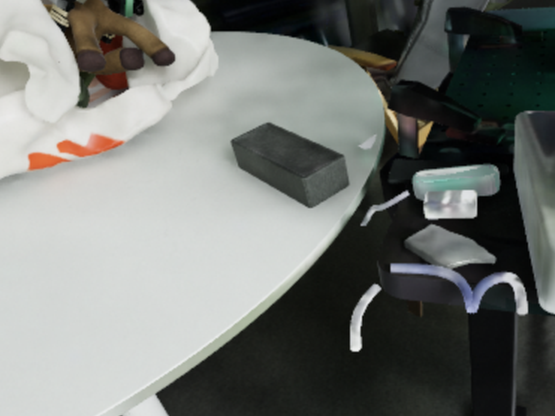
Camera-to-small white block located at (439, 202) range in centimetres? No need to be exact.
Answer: ~38 cm
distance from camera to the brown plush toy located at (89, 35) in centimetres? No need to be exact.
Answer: ~61 cm
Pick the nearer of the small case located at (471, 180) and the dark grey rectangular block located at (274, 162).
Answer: the small case
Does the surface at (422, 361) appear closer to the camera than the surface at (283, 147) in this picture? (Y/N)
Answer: N
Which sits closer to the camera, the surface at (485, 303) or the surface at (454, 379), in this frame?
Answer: the surface at (485, 303)
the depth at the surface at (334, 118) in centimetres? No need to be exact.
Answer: ~62 cm
